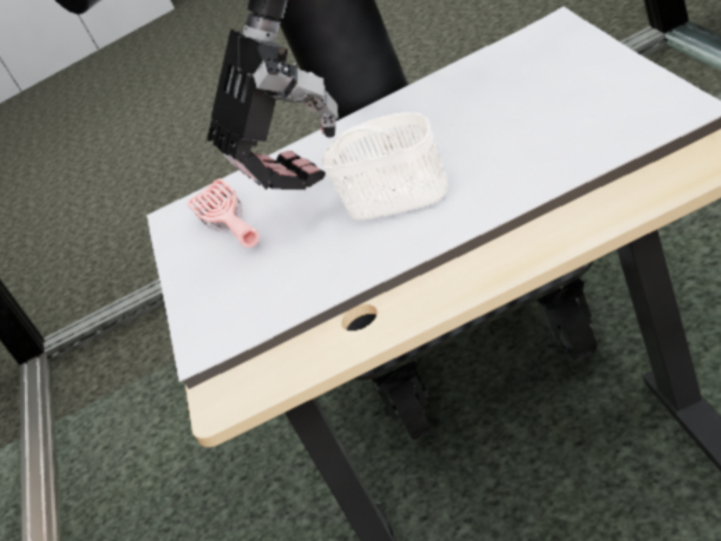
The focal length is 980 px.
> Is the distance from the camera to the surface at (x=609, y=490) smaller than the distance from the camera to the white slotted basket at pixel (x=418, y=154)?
No
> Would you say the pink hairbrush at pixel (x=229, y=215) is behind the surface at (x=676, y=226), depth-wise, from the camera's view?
No
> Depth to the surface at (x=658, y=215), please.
Somewhere near 4.0 ft.
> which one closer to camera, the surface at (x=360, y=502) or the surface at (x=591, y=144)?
The surface at (x=591, y=144) is in front.
